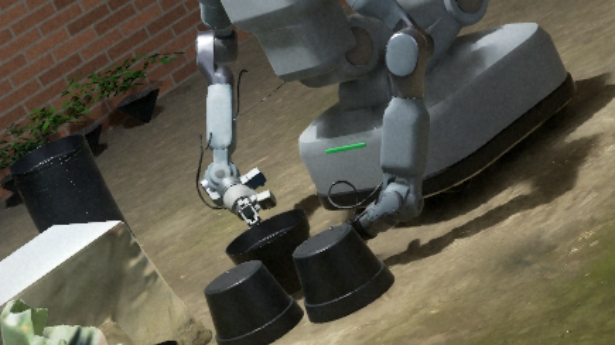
**Question:** Can you estimate how wide the black plastic pot near (243, 316) actually is?
A) 0.4 ft
B) 0.6 ft
**Answer:** B

